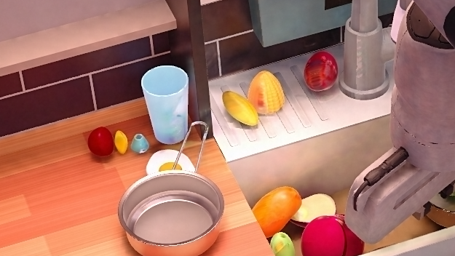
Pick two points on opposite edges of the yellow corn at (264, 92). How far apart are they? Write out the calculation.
True span ≈ 3.9 cm
Opposite edges: (254, 78), (278, 110)
Span in the image = √((278 - 254)² + (110 - 78)²) = 40 px
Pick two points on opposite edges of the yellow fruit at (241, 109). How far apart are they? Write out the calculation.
True span ≈ 4.6 cm
Opposite edges: (224, 92), (256, 124)
Span in the image = √((256 - 224)² + (124 - 92)²) = 45 px
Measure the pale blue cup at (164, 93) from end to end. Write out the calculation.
True span ≈ 7.5 cm
Opposite edges: (164, 65), (164, 143)
Span in the image = 143 - 65 = 78 px
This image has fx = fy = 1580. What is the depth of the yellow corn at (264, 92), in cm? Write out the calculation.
Depth = focal length · true span / span in the image = 1580 · 3.9 / 40 = 154.1 cm
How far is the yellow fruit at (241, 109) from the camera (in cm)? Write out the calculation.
Depth = focal length · true span / span in the image = 1580 · 4.6 / 45 = 161.5 cm
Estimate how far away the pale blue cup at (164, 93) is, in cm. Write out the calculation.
Depth = focal length · true span / span in the image = 1580 · 7.5 / 78 = 151.9 cm
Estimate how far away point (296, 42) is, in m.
1.576
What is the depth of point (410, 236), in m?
1.517
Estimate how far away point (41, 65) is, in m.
1.432
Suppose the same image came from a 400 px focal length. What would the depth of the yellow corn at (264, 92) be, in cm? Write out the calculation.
Depth = focal length · true span / span in the image = 400 · 3.9 / 40 = 39.0 cm
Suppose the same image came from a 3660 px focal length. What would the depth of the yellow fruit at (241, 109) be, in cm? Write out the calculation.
Depth = focal length · true span / span in the image = 3660 · 4.6 / 45 = 374.1 cm
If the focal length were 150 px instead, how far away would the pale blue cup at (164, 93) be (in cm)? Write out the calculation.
Depth = focal length · true span / span in the image = 150 · 7.5 / 78 = 14.4 cm
